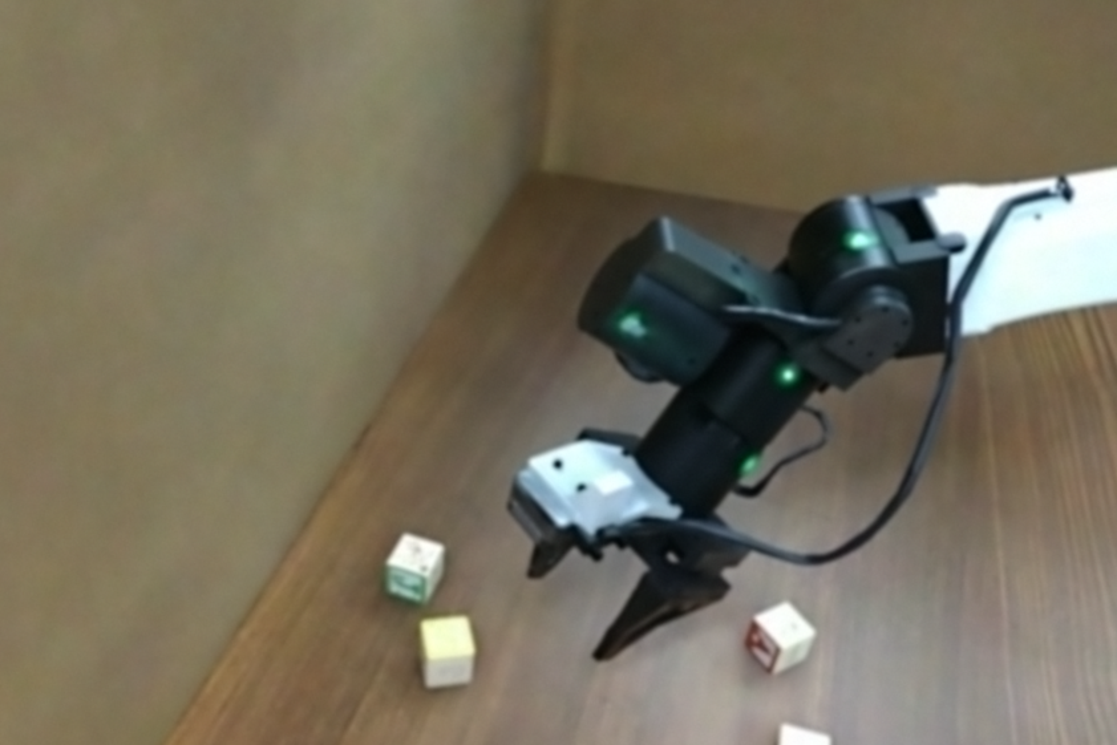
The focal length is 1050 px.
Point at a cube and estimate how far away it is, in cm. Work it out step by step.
Pixel: (438, 655)
Endpoints: (443, 619), (450, 685)
Apparent span = √((450 - 443)² + (685 - 619)²) = 66 px
Real span ≈ 4.2 cm
Depth = focal length × real span / apparent span = 1050 × 4.2 / 66 = 66.8 cm
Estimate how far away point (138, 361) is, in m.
0.503
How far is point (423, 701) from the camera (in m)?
0.668
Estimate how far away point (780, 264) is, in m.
0.564
